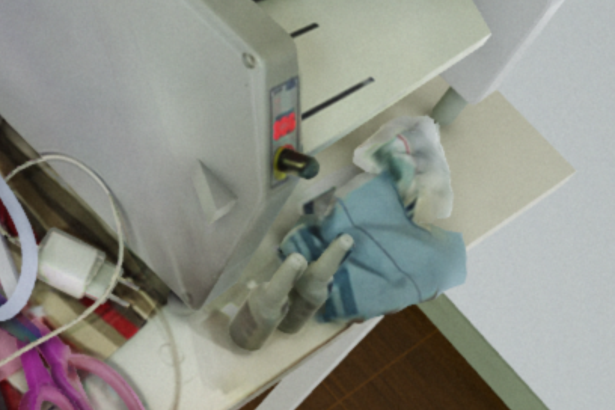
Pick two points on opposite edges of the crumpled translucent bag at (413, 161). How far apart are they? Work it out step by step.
Physical size ≈ 9.8 cm
Edge pixels: (380, 127), (452, 201)
Size in pixels = √((452 − 380)² + (201 − 127)²) = 103 px
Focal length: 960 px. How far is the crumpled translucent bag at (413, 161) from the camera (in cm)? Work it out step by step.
Distance = focal length × physical size / size in pixels = 960 × 9.8 / 103 = 91.3 cm
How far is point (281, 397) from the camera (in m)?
1.505
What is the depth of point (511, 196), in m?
1.007
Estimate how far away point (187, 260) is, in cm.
66.9
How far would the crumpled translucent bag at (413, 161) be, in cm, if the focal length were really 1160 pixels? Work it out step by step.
Distance = focal length × physical size / size in pixels = 1160 × 9.8 / 103 = 110.4 cm
